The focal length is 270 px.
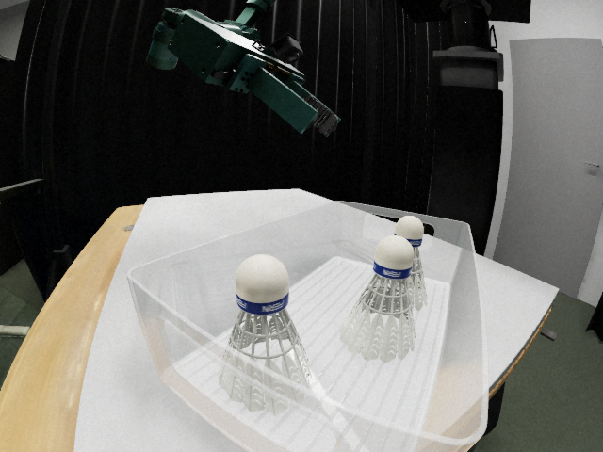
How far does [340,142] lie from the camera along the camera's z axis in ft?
6.912

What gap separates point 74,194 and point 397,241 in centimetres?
179.2

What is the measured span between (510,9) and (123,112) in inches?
68.93

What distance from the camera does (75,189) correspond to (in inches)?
47.40

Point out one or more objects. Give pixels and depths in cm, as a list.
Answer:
- white shuttlecock (256,282): 11.3 cm

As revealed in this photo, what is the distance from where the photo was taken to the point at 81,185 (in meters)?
1.205

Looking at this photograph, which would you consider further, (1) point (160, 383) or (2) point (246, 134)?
(2) point (246, 134)

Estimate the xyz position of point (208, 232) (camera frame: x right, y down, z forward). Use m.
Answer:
(-0.152, 0.010, 0.420)

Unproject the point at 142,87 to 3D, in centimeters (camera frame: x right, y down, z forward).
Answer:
(-91.6, -80.1, 121.2)

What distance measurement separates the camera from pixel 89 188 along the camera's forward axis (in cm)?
123.7

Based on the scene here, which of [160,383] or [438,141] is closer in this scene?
[160,383]

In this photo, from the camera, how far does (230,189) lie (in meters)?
1.658

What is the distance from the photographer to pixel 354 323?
17.3cm

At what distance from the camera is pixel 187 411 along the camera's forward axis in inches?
4.51

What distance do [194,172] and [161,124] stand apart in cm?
35.7

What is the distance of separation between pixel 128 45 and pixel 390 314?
72.21 inches

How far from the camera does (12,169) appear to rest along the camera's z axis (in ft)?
2.690

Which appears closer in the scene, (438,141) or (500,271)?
(500,271)
